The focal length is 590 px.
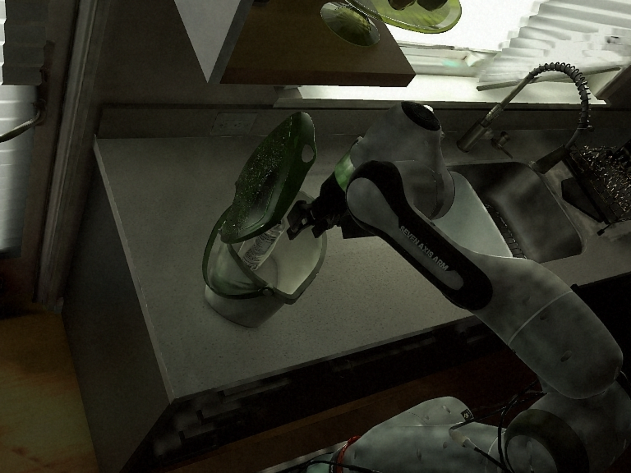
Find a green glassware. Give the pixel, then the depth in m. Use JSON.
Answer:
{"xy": [356, 24], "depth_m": 1.050}

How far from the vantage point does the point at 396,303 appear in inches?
58.13

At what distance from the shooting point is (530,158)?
2137 mm

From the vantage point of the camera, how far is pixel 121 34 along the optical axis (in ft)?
3.779

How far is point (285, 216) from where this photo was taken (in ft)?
4.268

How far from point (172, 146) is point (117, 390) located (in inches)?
25.13

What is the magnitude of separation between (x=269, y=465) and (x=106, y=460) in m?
0.676

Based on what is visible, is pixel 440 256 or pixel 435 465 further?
pixel 435 465

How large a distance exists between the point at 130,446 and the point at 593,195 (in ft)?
5.634

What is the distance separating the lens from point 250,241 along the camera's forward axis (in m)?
1.279

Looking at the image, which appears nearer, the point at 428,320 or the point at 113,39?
the point at 113,39

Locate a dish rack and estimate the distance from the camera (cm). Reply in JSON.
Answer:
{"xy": [600, 199], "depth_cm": 211.5}

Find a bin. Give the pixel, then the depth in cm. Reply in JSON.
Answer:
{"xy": [291, 267], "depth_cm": 130.8}

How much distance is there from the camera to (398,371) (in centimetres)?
203.0

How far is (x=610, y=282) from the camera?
2189 millimetres

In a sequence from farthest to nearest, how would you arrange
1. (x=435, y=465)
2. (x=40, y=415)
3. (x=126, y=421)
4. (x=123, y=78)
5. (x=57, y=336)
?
(x=57, y=336) > (x=40, y=415) > (x=126, y=421) > (x=123, y=78) > (x=435, y=465)

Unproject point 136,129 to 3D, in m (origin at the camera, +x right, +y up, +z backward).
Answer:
(-0.416, 0.250, -1.380)

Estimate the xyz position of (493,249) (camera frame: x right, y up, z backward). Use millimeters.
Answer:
(567, -41, -1888)

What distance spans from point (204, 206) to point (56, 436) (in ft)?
3.190

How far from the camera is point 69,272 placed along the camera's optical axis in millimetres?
1839
